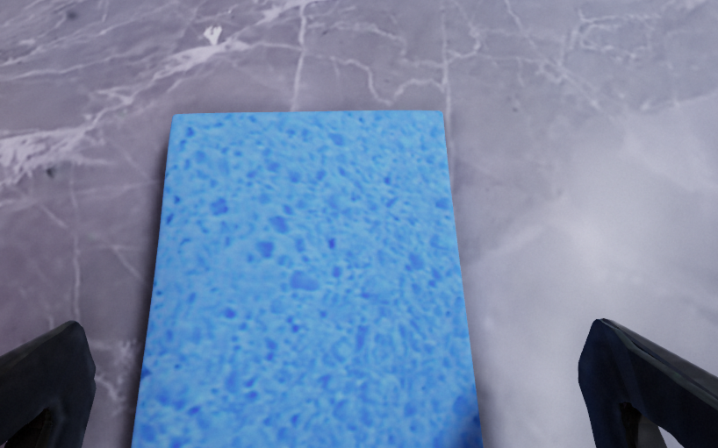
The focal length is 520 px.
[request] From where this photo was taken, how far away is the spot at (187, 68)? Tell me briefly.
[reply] 0.165 m or so.
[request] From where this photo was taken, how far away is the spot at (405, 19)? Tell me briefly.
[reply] 0.176 m or so.
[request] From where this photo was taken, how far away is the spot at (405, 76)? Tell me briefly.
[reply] 0.166 m or so.
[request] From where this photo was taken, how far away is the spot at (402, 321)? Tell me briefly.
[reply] 0.121 m or so.
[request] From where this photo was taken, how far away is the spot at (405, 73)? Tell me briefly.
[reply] 0.167 m or so.
